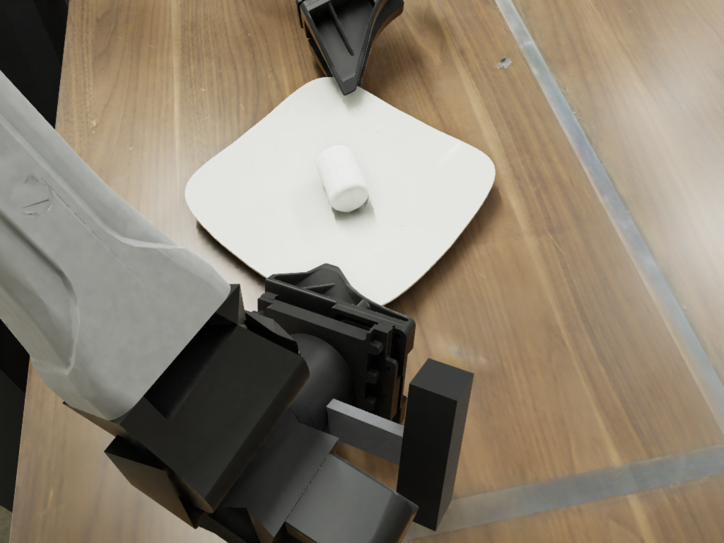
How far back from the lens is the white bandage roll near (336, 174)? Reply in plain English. The photo places the white bandage roll near (336, 174) at a depth of 53.3 cm.
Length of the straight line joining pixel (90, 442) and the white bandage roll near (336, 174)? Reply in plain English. In the real scene, pixel (90, 442) and the white bandage roll near (336, 174) are separated by 26.6 cm, point to point.
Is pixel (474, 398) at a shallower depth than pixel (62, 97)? Yes.
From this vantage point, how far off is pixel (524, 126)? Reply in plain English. Relative to the camera, pixel (524, 126) sits at a depth of 62.3 cm.
